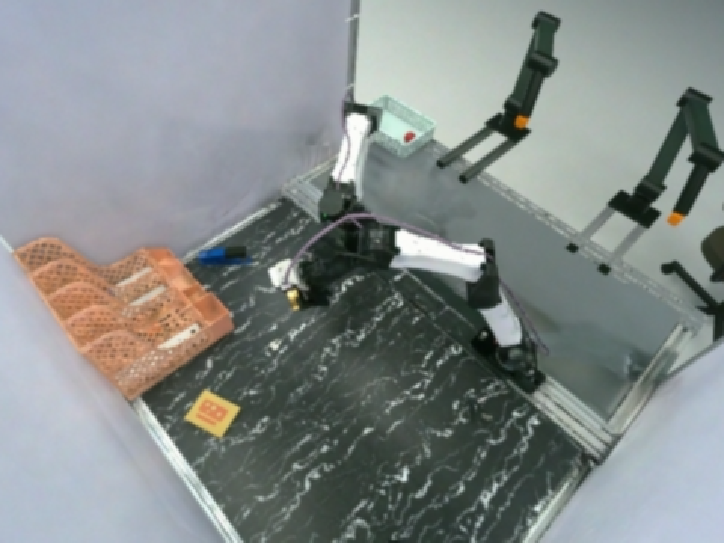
### Looking at this photo, is the orange file organizer @ (x=181, y=281) or the pale mint basket @ (x=389, y=127) farther from where the picture was taken?
pale mint basket

### Please tell me the depth of the point at (x=509, y=465) as seen from the camera. In feet, please. Just the number.
3.6

### Work out which of the point at (x=386, y=447) and the point at (x=145, y=267) is closer to the camera.
point at (x=386, y=447)

